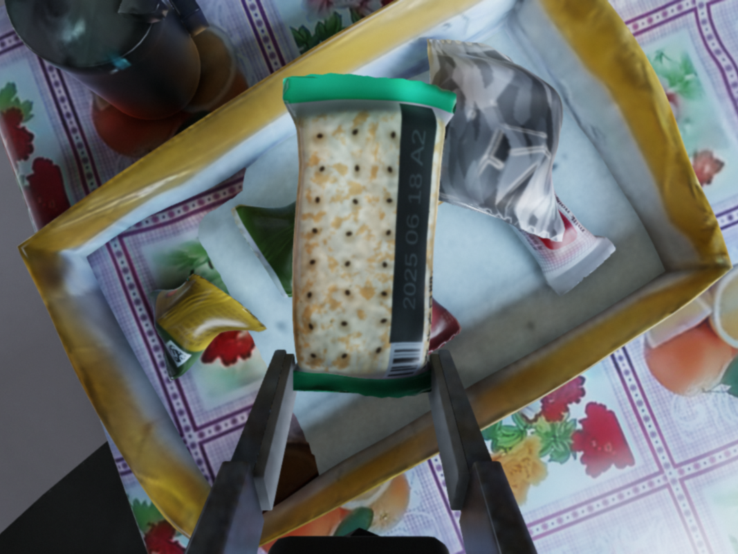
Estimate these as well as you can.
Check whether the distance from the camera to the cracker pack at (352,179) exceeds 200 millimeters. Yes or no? no
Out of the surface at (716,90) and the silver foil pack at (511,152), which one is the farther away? surface at (716,90)
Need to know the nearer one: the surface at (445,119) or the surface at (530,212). surface at (445,119)
